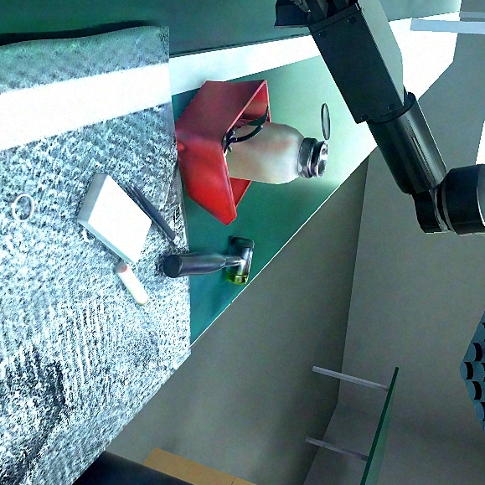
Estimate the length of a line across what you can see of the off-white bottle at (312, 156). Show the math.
True size ≈ 4.2 cm
Edges: (309, 178), (315, 138)
Size in pixels = √((315 − 309)² + (178 − 138)²) = 40 px
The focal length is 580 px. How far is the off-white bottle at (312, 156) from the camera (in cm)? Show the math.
Distance from the camera = focal length × true size ÷ size in pixels = 580 × 4.2 ÷ 40 = 60.9 cm
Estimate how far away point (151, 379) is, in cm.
62.6
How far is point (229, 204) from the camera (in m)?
0.604
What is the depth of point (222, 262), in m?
0.697
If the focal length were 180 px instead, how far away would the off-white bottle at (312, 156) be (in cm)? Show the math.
Distance from the camera = focal length × true size ÷ size in pixels = 180 × 4.2 ÷ 40 = 18.9 cm
